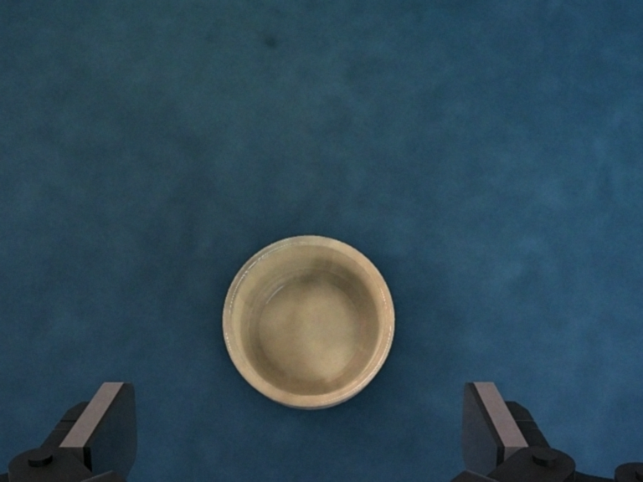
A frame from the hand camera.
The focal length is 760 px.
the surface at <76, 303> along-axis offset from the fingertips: 94 mm
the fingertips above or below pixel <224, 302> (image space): below
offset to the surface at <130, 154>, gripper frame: 72 mm to the left, 54 mm up, 120 mm forward
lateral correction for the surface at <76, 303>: left
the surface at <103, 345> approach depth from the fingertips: 86 mm
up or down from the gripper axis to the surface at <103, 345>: down
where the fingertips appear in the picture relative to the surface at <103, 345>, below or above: below
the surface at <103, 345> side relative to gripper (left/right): left
